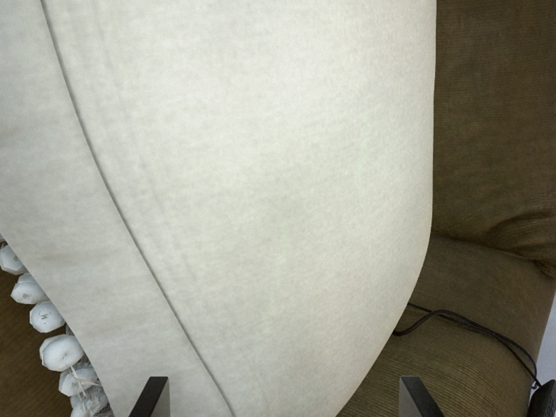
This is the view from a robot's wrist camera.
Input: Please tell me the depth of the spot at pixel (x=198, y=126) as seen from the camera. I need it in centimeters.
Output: 22.1 centimeters.
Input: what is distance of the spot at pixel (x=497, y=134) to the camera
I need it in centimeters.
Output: 66.4 centimeters.
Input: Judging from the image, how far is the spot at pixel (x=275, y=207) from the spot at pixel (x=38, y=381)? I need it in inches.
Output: 6.9 inches.
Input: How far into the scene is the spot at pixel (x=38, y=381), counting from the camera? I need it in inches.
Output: 11.6 inches.
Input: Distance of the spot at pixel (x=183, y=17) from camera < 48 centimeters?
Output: Yep.
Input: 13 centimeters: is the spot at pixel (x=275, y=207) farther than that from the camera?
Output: Yep.
